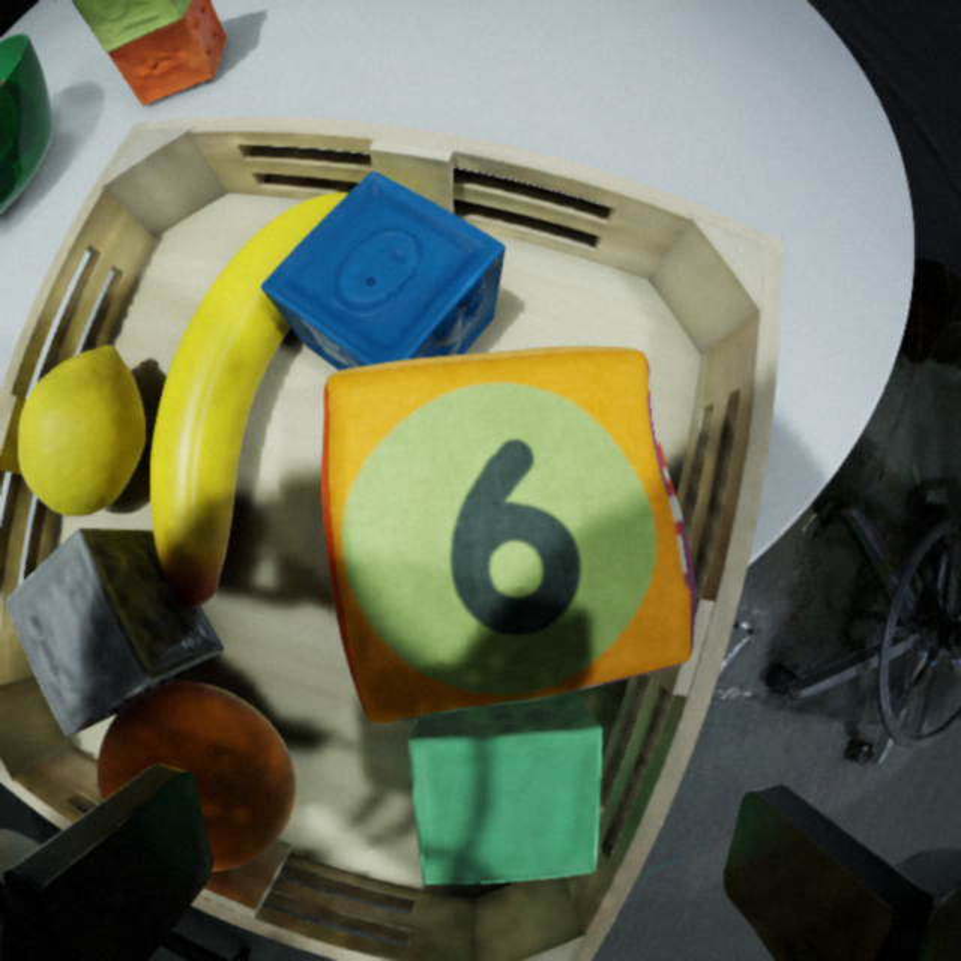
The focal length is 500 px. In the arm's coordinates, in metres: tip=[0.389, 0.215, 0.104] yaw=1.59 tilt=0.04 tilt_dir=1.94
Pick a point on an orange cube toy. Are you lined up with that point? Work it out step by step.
Orange cube toy: pixel (539, 586)
Where the gripper would land: (462, 665)
Offset right in the picture ≈ 0.017 m
Offset up in the picture ≈ 0.039 m
Picture right, in the arm's axes = (cos(yaw), sin(yaw)) = (cos(1.59), sin(1.59)) = (-0.019, 1.000)
Picture up, in the arm's axes = (-sin(yaw), cos(yaw)) = (-1.000, -0.019)
Move = offset right · picture right + offset up · picture up = 0.017 · (-0.019, 1.000) + 0.039 · (-1.000, -0.019) = (-0.039, 0.016) m
Target = tip + move = (0.389, 0.215) + (-0.039, 0.016) = (0.350, 0.231) m
Distance to move = √((-0.039)² + 0.016²) = 0.042 m
Lined up (within 0.02 m)? 0.042 ≥ 0.02, so no
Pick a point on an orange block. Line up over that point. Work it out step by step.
Orange block: pixel (147, 65)
Where the gripper would land: (462, 665)
Offset right in the picture ≈ -0.194 m
Offset up in the picture ≈ 0.315 m
Picture right, in the arm's axes = (cos(yaw), sin(yaw)) = (cos(1.59), sin(1.59)) = (-0.019, 1.000)
Picture up, in the arm's axes = (-sin(yaw), cos(yaw)) = (-1.000, -0.019)
Move = offset right · picture right + offset up · picture up = -0.194 · (-0.019, 1.000) + 0.315 · (-1.000, -0.019) = (-0.311, -0.200) m
Target = tip + move = (0.389, 0.215) + (-0.311, -0.200) = (0.078, 0.015) m
Distance to move = √((-0.311)² + (-0.200)²) = 0.370 m
Lined up to begin with (within 0.02 m)? 0.370 ≥ 0.02, so no
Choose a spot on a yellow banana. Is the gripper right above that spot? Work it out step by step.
Yellow banana: pixel (201, 517)
Where the gripper would land: (462, 665)
Offset right in the picture ≈ -0.089 m
Offset up in the picture ≈ 0.054 m
Picture right, in the arm's axes = (cos(yaw), sin(yaw)) = (cos(1.59), sin(1.59)) = (-0.019, 1.000)
Picture up, in the arm's axes = (-sin(yaw), cos(yaw)) = (-1.000, -0.019)
Move = offset right · picture right + offset up · picture up = -0.089 · (-0.019, 1.000) + 0.054 · (-1.000, -0.019) = (-0.052, -0.090) m
Target = tip + move = (0.389, 0.215) + (-0.052, -0.090) = (0.337, 0.125) m
Distance to move = √((-0.052)² + (-0.090)²) = 0.104 m
Lined up (within 0.02 m)? 0.104 ≥ 0.02, so no
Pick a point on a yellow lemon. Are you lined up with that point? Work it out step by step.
Yellow lemon: pixel (81, 398)
Where the gripper would land: (462, 665)
Offset right in the picture ≈ -0.133 m
Offset up in the picture ≈ 0.092 m
Picture right, in the arm's axes = (cos(yaw), sin(yaw)) = (cos(1.59), sin(1.59)) = (-0.019, 1.000)
Picture up, in the arm's axes = (-sin(yaw), cos(yaw)) = (-1.000, -0.019)
Move = offset right · picture right + offset up · picture up = -0.133 · (-0.019, 1.000) + 0.092 · (-1.000, -0.019) = (-0.089, -0.135) m
Target = tip + move = (0.389, 0.215) + (-0.089, -0.135) = (0.300, 0.080) m
Distance to move = √((-0.089)² + (-0.135)²) = 0.162 m
Lined up (within 0.02 m)? 0.162 ≥ 0.02, so no
